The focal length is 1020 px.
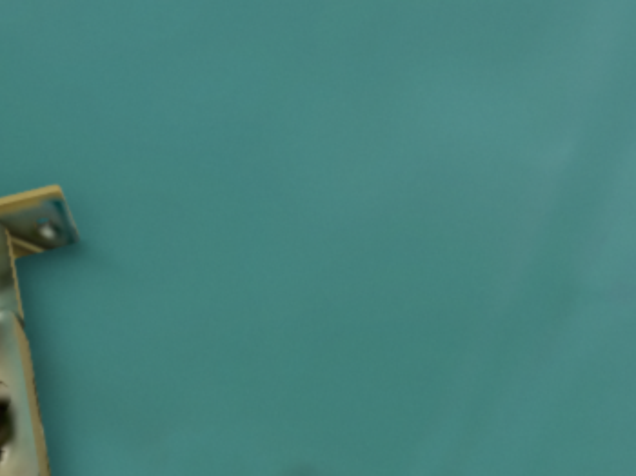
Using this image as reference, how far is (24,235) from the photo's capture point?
1.002 ft

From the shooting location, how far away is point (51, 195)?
0.969ft

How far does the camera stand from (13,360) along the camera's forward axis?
0.883 ft

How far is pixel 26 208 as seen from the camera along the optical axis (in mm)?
296

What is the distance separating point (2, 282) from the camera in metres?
0.284

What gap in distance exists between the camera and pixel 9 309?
28.0 cm
